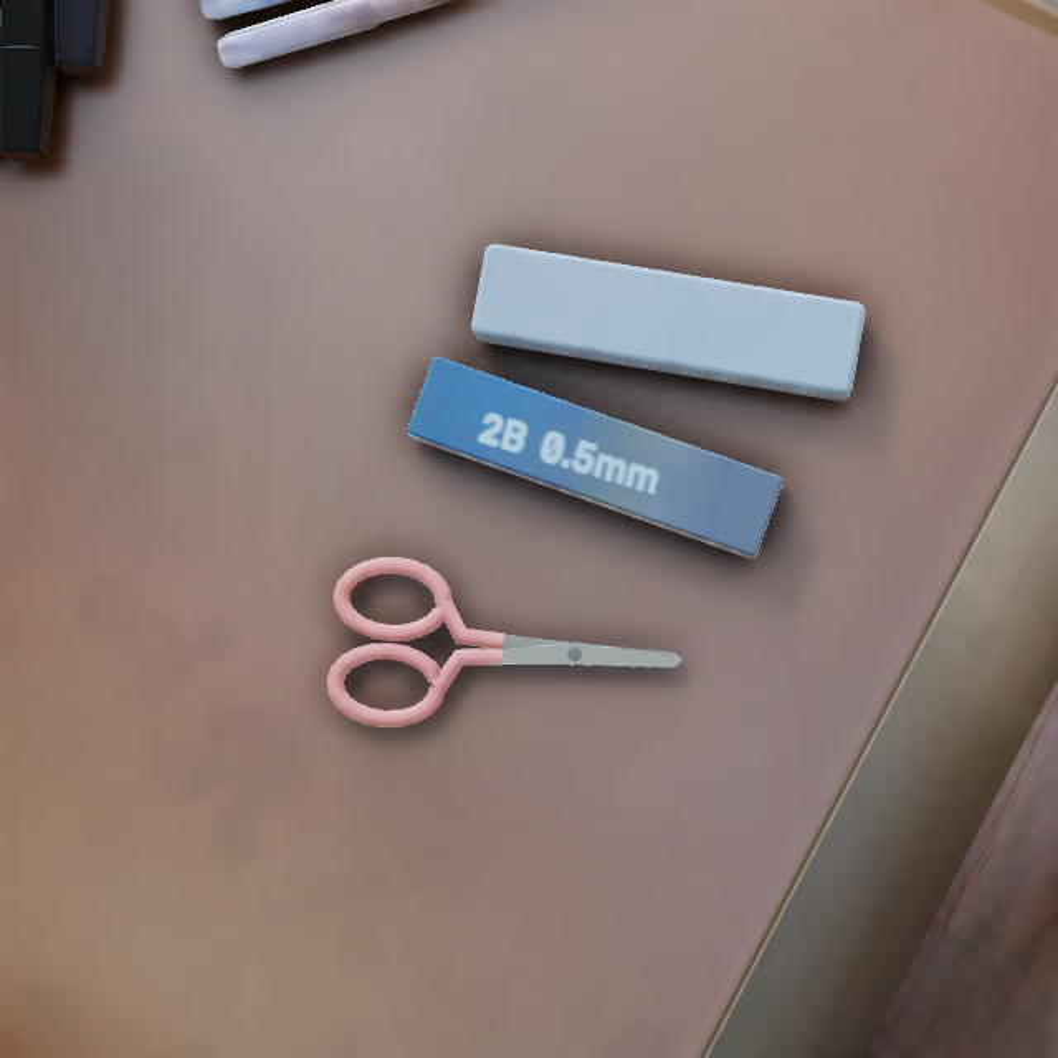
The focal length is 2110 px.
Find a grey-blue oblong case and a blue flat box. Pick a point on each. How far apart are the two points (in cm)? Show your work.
Grey-blue oblong case: pixel (541, 286), depth ~ 58.3 cm
Blue flat box: pixel (458, 425), depth ~ 58.1 cm
Difference across the image ~ 4.5 cm
Depth difference = 58.3 - 58.1 = 0.2 cm
Total distance = sqrt(difference across the image**2 + depth difference**2) = sqrt(4.5**2 + 0.2**2) = 4.5 cm
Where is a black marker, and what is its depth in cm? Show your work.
Location: (83, 35)
Opposite edges: (54, 37), (105, 37)
Size in pixels = 105 - 54 = 51 px
Physical size ~ 1.4 cm
Distance = focal length * physical size / size in pixels = 2110 * 1.4 / 51 = 57.9 cm
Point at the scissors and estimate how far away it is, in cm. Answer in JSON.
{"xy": [503, 643], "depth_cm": 58.6}
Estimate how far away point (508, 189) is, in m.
0.60
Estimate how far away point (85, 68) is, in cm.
60.6
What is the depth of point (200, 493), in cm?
60.1
